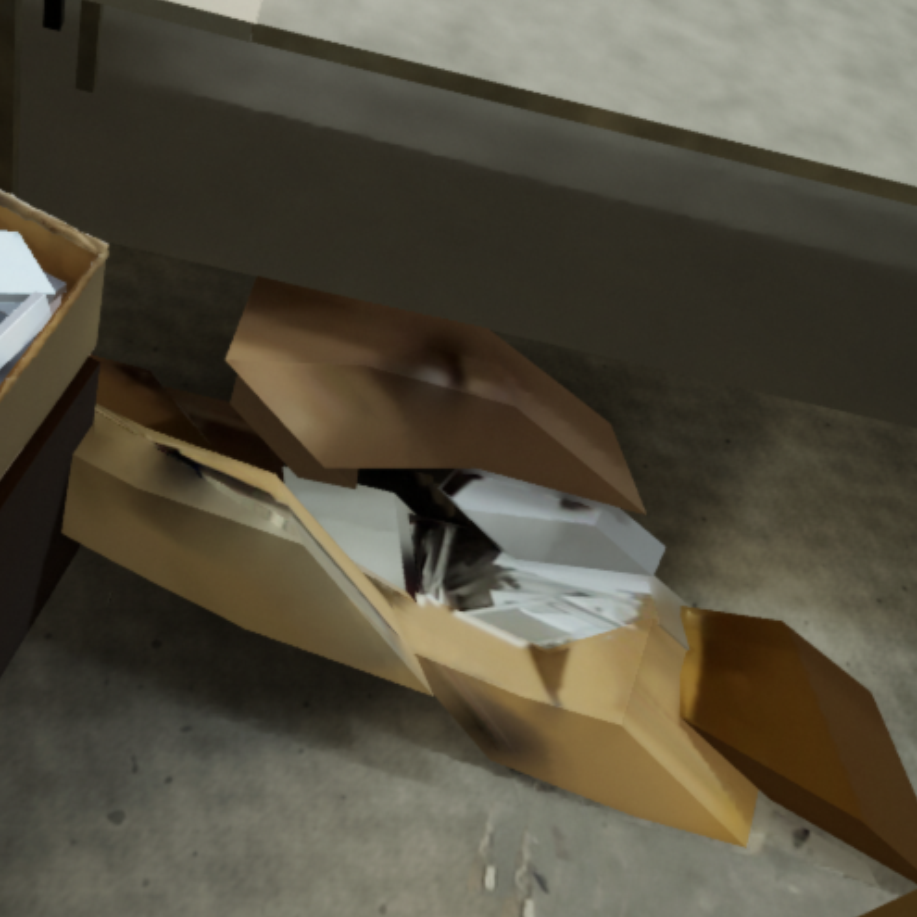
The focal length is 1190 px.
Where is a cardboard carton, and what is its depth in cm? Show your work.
Location: (332, 397)
Edge pixels: (428, 468), (461, 322)
Size in pixels = sqrt((461 - 428)^2 + (468 - 322)^2) = 150 px
Physical size: about 23.4 cm
Distance = focal length * physical size / size in pixels = 1190 * 23.4 / 150 = 185.6 cm
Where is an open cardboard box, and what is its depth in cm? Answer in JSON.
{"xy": [628, 751], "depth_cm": 178.6}
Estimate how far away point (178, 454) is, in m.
1.675
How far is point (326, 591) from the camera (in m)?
1.664
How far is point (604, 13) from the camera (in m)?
1.613
